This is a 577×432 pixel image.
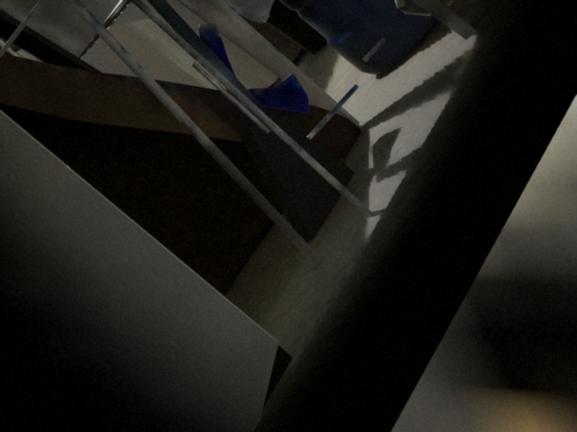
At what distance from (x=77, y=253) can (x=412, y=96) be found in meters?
0.768

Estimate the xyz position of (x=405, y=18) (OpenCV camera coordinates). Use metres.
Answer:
(0.197, -0.334, 2.903)

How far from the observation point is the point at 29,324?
2040 mm

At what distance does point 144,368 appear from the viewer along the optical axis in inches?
82.36

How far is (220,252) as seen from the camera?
2.890 metres

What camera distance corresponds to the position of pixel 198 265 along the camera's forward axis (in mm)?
2866

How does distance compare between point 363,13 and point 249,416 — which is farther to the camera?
point 363,13

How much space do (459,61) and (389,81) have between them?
362 millimetres

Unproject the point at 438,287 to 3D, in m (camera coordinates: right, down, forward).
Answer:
(0.170, 0.081, 1.953)

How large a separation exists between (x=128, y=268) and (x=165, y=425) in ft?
0.658

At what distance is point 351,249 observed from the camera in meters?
2.344

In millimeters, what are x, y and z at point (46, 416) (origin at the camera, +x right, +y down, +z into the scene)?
(-283, 234, 2010)

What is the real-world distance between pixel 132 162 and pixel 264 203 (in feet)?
1.107

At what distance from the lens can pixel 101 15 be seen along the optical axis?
11.914ft

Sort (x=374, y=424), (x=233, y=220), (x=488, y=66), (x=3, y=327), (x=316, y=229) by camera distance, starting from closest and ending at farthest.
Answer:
(x=374, y=424) < (x=3, y=327) < (x=488, y=66) < (x=316, y=229) < (x=233, y=220)

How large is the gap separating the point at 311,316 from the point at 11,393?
0.456 metres

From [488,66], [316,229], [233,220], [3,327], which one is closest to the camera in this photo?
[3,327]

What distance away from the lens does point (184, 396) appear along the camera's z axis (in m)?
2.104

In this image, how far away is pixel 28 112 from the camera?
2.591 metres

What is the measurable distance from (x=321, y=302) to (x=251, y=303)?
0.375 meters

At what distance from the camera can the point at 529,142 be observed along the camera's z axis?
2079mm

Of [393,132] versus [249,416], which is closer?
[249,416]

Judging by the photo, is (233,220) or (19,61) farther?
(233,220)
